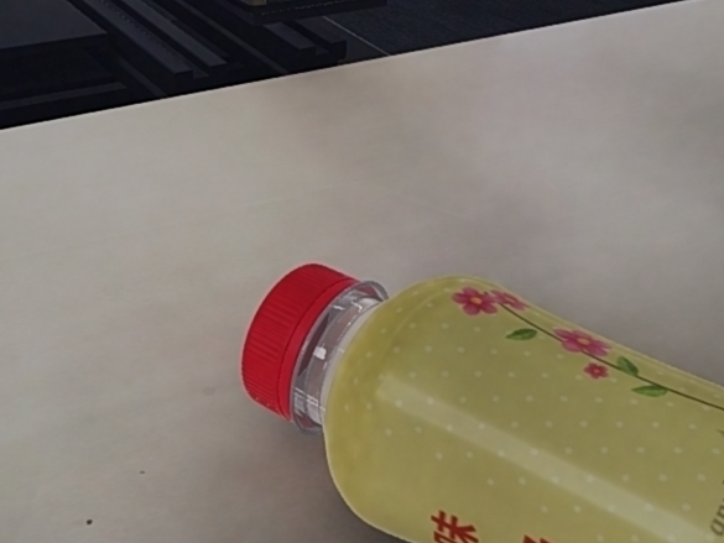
the spot at x=277, y=384 compared to the spot at x=249, y=213, nearer ... the spot at x=277, y=384
the spot at x=43, y=260 compared to the spot at x=45, y=460, nearer ... the spot at x=45, y=460
viewer distance to the spot at x=51, y=137 ... 46.4 centimetres
distance from the spot at x=277, y=384 to the spot at x=45, y=460 ... 6.8 centimetres
camera depth of the spot at x=198, y=214 ... 41.9 centimetres
depth reading for the spot at x=683, y=202 ... 45.6 centimetres
